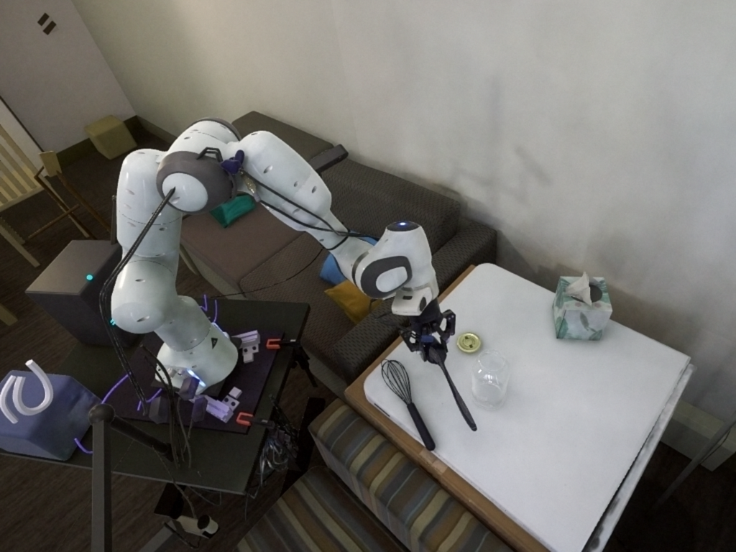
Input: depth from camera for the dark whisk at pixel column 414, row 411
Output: That's 1.065 m.
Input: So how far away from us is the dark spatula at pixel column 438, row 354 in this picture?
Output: That's 1.029 m.
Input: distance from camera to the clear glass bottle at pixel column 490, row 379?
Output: 0.968 m or so.
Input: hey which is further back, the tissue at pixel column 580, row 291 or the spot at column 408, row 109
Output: That's the spot at column 408, row 109.
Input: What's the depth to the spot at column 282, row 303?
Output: 1.342 m or so.
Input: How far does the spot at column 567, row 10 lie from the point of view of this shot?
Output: About 0.996 m from the camera.
